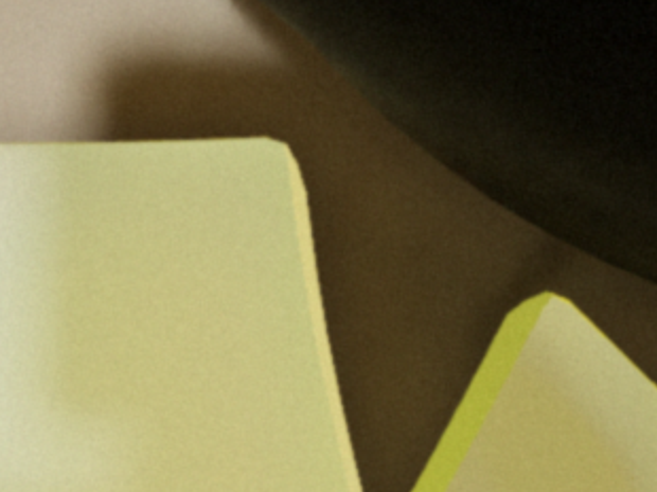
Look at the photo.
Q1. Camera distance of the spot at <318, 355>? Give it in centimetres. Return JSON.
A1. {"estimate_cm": 9.8}

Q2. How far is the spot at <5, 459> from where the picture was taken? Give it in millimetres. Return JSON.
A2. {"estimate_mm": 96}

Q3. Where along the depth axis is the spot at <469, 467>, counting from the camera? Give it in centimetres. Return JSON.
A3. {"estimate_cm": 10.7}

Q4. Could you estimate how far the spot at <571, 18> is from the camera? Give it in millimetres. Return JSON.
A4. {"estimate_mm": 69}

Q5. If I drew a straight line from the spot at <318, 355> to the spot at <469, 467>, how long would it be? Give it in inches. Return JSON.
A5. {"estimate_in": 0.6}

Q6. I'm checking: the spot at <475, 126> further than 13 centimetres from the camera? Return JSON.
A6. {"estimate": false}

